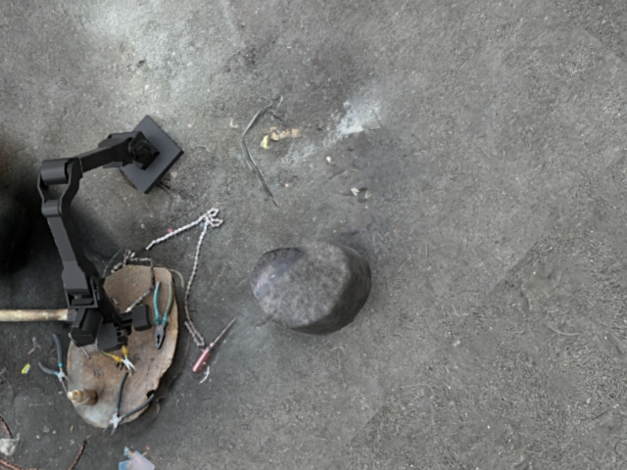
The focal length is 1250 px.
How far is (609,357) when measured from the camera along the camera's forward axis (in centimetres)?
264.4

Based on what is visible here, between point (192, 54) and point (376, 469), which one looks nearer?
point (376, 469)

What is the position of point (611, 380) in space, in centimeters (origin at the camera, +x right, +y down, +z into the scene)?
(62.8, 30.6, 263.6)

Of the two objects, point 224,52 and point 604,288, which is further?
point 224,52

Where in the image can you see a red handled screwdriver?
[206, 357]

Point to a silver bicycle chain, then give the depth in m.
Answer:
[192,330], 2.985 m

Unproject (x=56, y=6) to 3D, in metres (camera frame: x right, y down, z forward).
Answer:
(-0.666, -0.593, 3.243)

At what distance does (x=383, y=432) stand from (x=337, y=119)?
0.734 m

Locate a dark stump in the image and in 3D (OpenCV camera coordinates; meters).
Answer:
(318,304), at (0.012, 0.151, 2.739)

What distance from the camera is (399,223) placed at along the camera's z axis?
284.3cm

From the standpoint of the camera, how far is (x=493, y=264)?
9.056ft

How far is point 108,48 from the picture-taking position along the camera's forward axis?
3170 mm

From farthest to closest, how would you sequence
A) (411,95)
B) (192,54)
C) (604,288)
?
(192,54), (411,95), (604,288)

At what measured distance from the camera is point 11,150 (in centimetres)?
323.5

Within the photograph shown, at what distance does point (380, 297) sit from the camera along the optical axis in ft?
9.325

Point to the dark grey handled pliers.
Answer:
(115,420)

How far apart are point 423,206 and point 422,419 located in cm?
47.8

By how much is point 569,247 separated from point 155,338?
38.69 inches

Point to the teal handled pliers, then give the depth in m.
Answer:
[164, 321], 2.946 m

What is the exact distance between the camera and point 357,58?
293.7 cm

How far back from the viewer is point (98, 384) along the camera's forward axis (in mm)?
2999

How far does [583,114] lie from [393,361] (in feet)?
2.264
